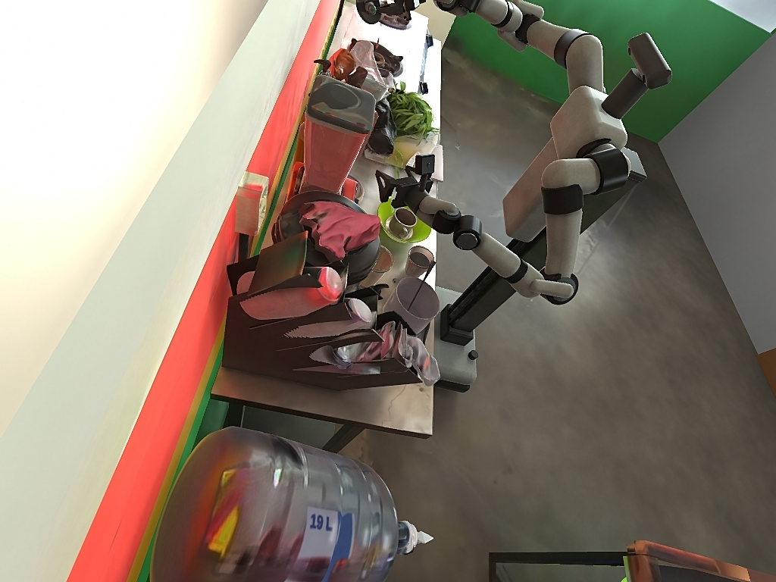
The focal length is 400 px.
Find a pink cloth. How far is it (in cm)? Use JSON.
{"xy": [328, 222], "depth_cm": 78.1}
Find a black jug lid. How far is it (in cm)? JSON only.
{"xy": [358, 110], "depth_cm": 80.4}
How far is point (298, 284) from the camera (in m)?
0.611
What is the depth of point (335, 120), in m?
0.785
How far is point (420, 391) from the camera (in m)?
1.015
